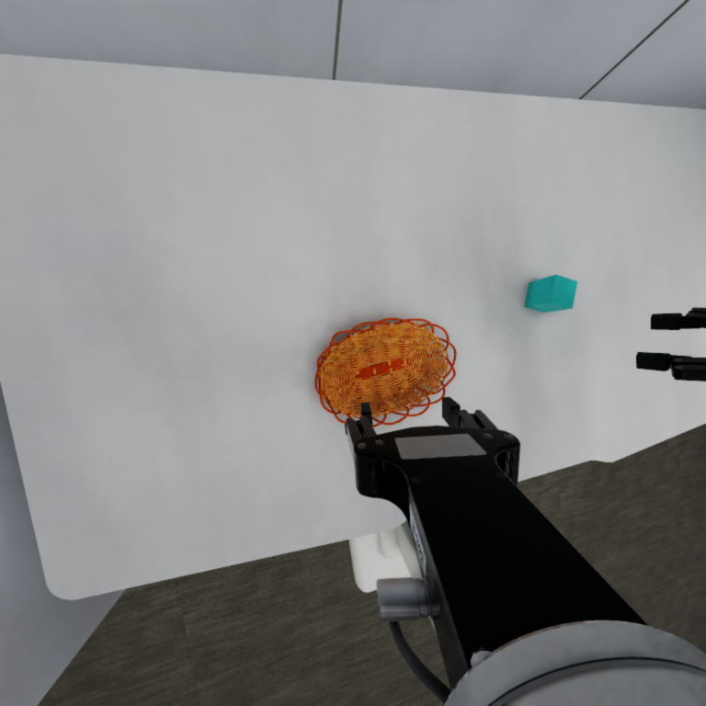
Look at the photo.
In the image from the wrist camera, what shift lines the gripper up on the teal block?
0.242 meters to the right; 0.109 meters up.
In which lateral direction, left or right, does the spot at pixel (83, 498) sit relative to the gripper?
Left.
fingertips to the orange basket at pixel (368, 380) under 0.3 meters? Reply YES or NO.
YES.
How far in front of the tool tip does the teal block sit along the approach axis, ignoring sideways offset?
0.142 meters.
What is the forward (approach-axis) distance from the jaw tips to the spot at pixel (308, 121)?
0.146 meters.
Do I correct left or right to get aligned with the spot at pixel (308, 121)?
Left.
Q: in the gripper frame, how should the end effector translate to align with the spot at pixel (107, 445)?
0.323 meters to the left; 0.064 meters down.
Range to the spot at pixel (83, 498)?
0.247 meters.
